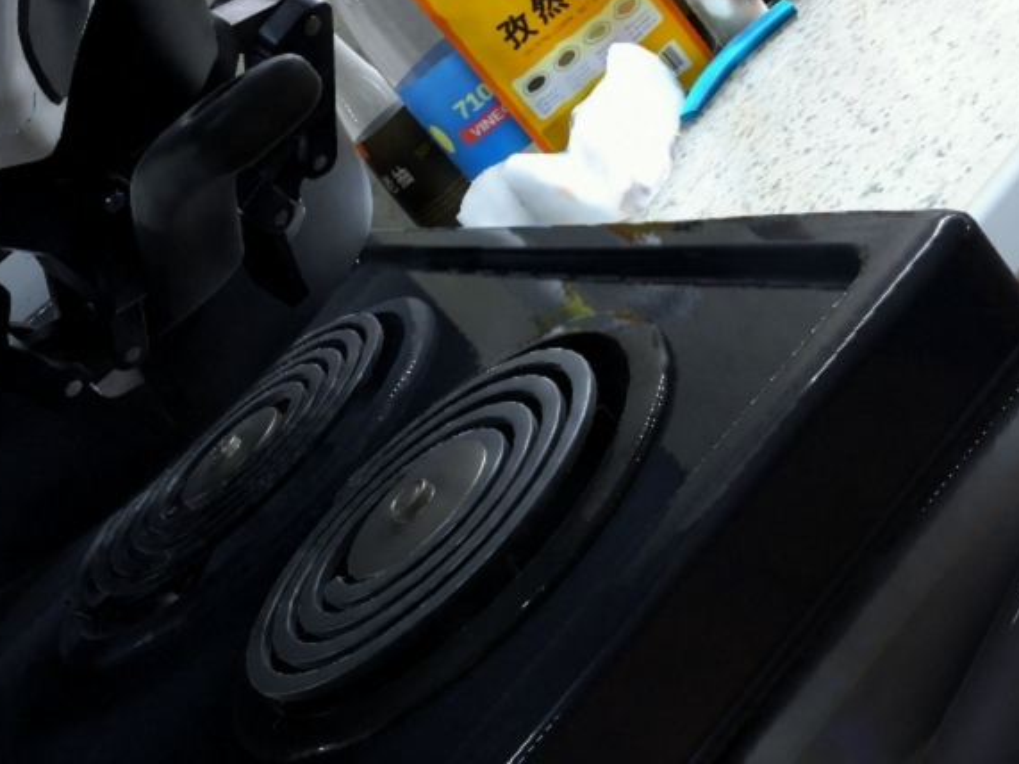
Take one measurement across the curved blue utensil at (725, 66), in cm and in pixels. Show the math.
Actual size ≈ 9.4 cm
Edges: (681, 112), (788, 1)
Size in pixels = √((788 - 681)² + (112 - 1)²) = 154 px
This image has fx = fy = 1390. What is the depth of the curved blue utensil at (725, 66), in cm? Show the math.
Distance from the camera = focal length × actual size / size in pixels = 1390 × 9.4 / 154 = 84.8 cm
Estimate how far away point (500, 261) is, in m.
0.635
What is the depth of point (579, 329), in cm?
49.5
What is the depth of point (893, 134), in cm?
58.7
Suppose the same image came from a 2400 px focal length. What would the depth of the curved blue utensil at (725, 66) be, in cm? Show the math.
Distance from the camera = focal length × actual size / size in pixels = 2400 × 9.4 / 154 = 146.5 cm
